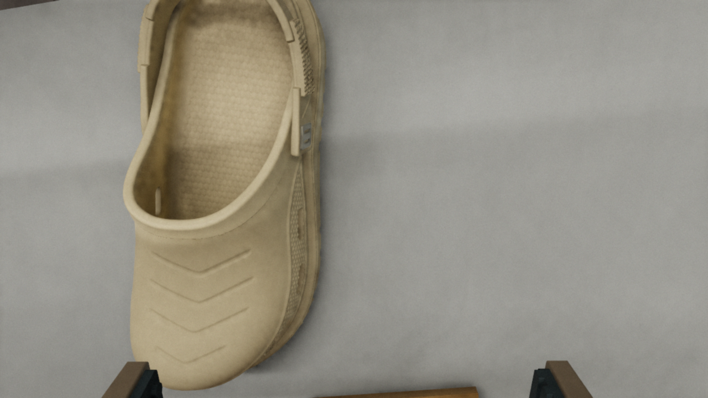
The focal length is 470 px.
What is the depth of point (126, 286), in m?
0.342
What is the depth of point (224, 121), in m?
0.286
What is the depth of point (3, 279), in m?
0.347
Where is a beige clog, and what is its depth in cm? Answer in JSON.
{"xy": [238, 223], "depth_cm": 24.0}
